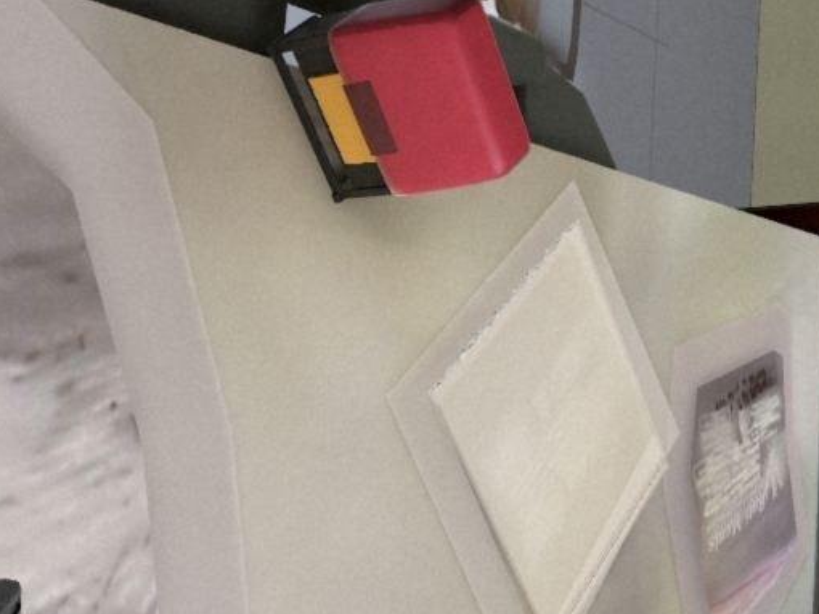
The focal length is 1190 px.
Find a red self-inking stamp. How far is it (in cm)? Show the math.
Pixel: (411, 57)
Edges: (366, 4), (432, 192)
Apparent size = sqrt((432 - 366)^2 + (192 - 4)^2) = 199 px
Real size: about 7.4 cm
Distance = focal length * real size / apparent size = 1190 * 7.4 / 199 = 44.3 cm
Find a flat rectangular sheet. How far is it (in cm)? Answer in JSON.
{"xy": [554, 421], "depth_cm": 61.1}
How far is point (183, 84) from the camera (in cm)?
43.7
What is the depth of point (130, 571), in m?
0.416
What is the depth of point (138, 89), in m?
0.422
